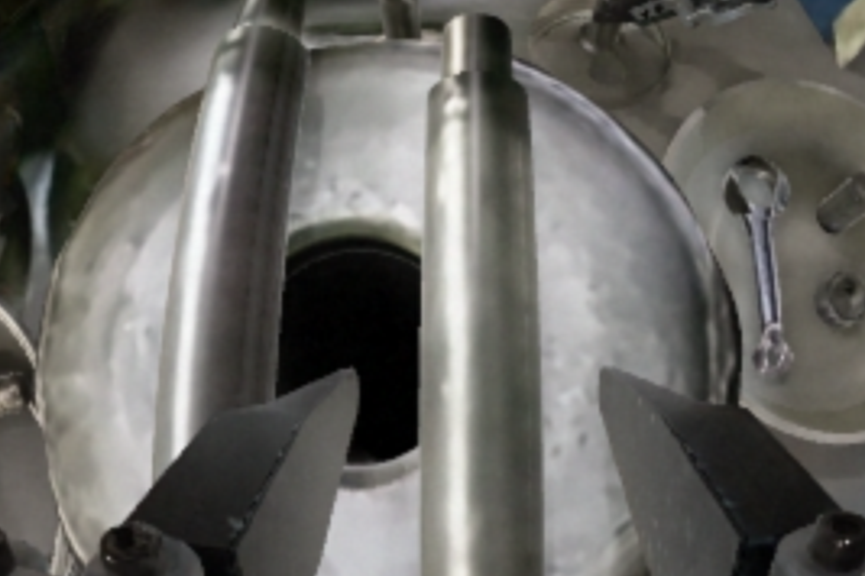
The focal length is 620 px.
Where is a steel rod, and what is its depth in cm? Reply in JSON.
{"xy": [461, 467], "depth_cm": 10.0}
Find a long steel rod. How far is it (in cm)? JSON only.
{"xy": [247, 153], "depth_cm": 12.0}
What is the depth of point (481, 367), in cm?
10.5
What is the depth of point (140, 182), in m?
0.143
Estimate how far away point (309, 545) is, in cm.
6.7
